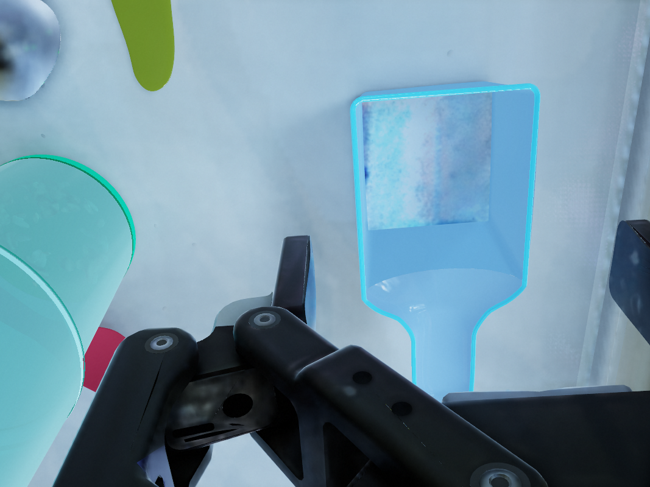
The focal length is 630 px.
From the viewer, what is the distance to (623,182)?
0.835ft

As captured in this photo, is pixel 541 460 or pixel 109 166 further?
pixel 109 166

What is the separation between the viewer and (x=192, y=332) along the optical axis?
0.29m

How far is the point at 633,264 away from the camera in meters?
0.15

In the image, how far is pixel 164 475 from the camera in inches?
3.88

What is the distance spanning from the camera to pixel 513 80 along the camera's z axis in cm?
23.4

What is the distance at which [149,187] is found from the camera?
0.26m

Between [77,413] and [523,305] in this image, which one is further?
[77,413]

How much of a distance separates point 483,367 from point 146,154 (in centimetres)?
17.6

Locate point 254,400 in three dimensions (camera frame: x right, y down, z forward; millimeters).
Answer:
(-13, 29, 118)

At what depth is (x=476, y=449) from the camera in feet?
0.26

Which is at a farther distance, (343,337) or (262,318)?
(343,337)

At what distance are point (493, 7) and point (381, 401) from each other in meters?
0.18

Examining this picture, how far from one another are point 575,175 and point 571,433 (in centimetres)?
18.1

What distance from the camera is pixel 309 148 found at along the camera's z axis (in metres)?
0.25

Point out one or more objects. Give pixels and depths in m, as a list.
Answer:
- green flat utensil (158, 36): 0.226 m
- blue scoop (441, 204): 0.250 m

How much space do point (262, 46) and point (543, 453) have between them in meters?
0.18

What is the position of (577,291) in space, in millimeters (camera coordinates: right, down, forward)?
(110, 21, 274)
